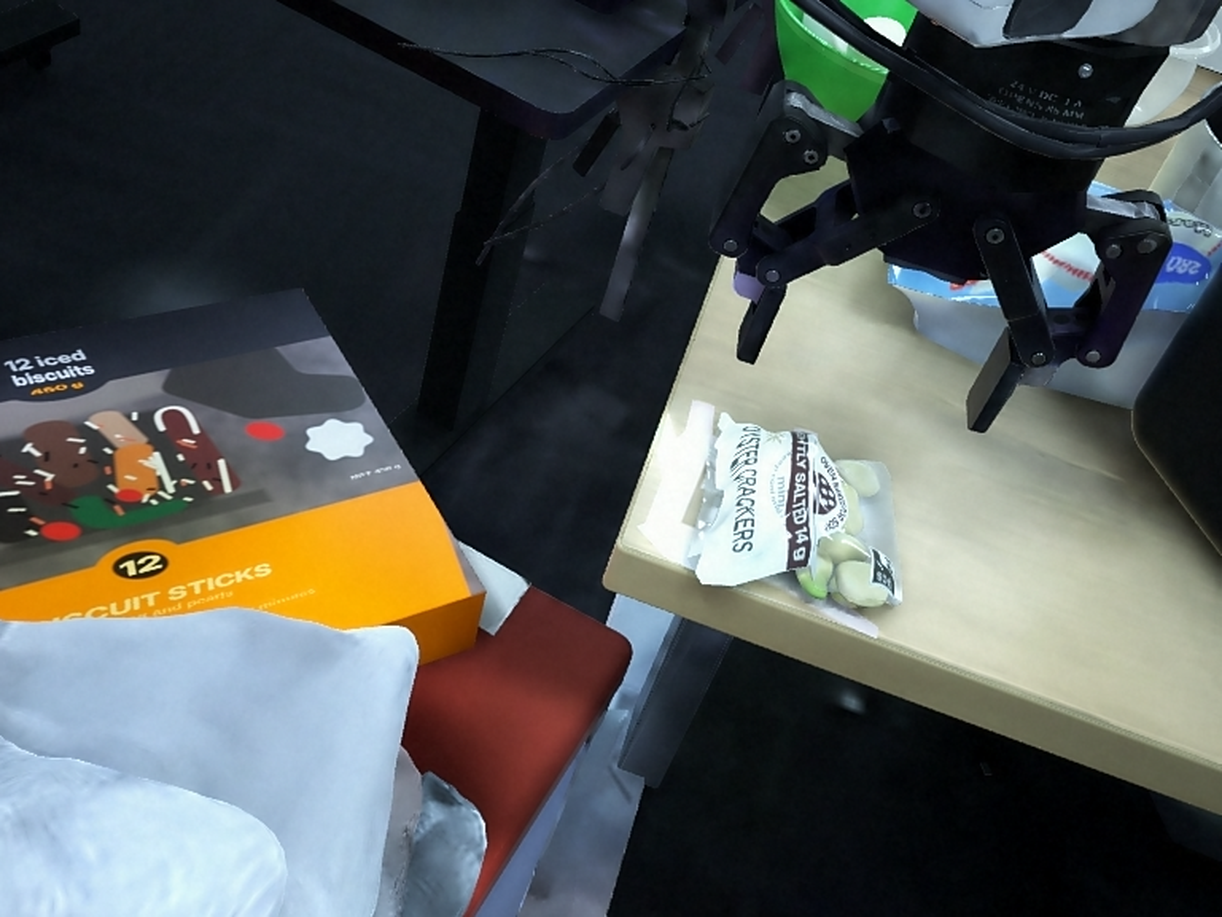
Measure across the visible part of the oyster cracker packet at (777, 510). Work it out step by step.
Real size ≈ 8.7 cm
Endpoints: (703, 496), (897, 535)
Apparent size = √((897 - 703)² + (535 - 496)²) = 198 px
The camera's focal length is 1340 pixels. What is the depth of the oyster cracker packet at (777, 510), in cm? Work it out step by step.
Distance from the camera = focal length × real size / apparent size = 1340 × 8.7 / 198 = 58.9 cm
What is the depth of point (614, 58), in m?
0.859
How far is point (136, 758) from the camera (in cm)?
36.0
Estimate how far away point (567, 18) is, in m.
0.881
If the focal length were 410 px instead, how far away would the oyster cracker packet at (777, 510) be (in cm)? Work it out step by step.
Distance from the camera = focal length × real size / apparent size = 410 × 8.7 / 198 = 18.0 cm
